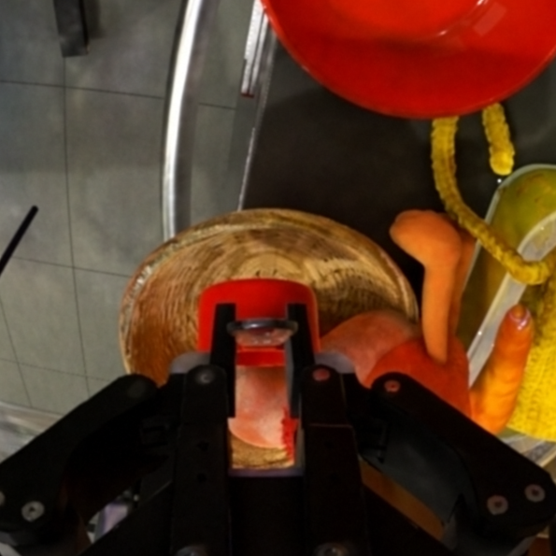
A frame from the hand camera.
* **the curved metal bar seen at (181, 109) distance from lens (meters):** 0.318
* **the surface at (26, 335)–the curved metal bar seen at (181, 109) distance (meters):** 1.658
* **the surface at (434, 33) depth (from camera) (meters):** 0.212
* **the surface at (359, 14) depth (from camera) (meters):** 0.207
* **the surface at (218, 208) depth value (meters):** 1.315
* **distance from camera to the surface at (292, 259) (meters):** 0.302
